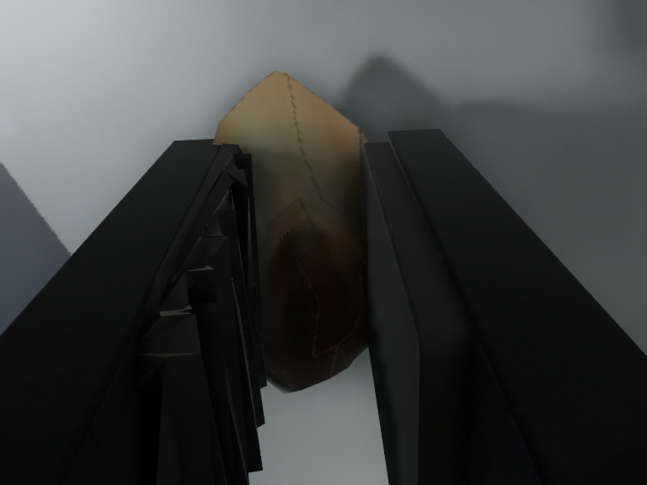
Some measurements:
> Looking at this photo, what's the depth of pixel x=195, y=60 in m? Leave out the unit.
0.105
> how far is it pixel x=195, y=60 to pixel x=584, y=127
Use m. Leave out the unit.
0.065
> What distance separates pixel x=605, y=150 from the camera in m? Leave out the unit.
0.111
